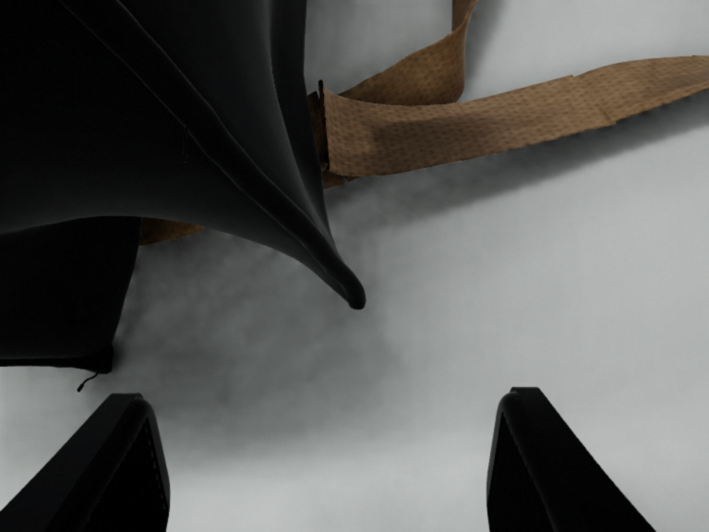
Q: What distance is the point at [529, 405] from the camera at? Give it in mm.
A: 83 mm
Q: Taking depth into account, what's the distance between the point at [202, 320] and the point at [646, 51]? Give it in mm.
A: 159 mm
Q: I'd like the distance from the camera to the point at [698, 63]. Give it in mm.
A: 190 mm
